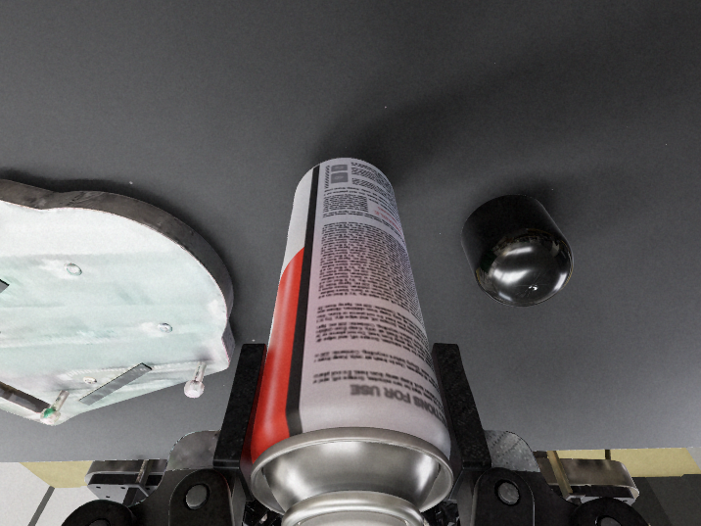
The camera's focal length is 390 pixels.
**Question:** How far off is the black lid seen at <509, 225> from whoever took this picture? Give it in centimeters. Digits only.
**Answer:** 21.0

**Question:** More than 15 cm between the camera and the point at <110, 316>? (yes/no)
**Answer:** Yes.

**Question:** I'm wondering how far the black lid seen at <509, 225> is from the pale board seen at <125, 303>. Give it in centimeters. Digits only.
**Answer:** 24.6

